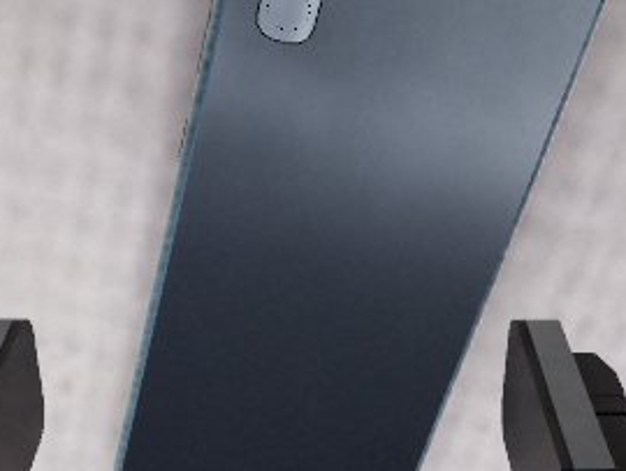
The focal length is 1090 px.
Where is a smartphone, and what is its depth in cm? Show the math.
Location: (358, 96)
Edges: (179, 155), (509, 247)
Size in the image = sqrt((509 - 179)^2 + (247 - 155)^2) = 343 px
True size ≈ 7.4 cm
Distance from the camera = focal length * true size / size in the image = 1090 * 7.4 / 343 = 23.5 cm
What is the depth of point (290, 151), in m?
0.225
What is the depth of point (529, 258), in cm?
25.1
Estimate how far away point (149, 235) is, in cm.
24.7
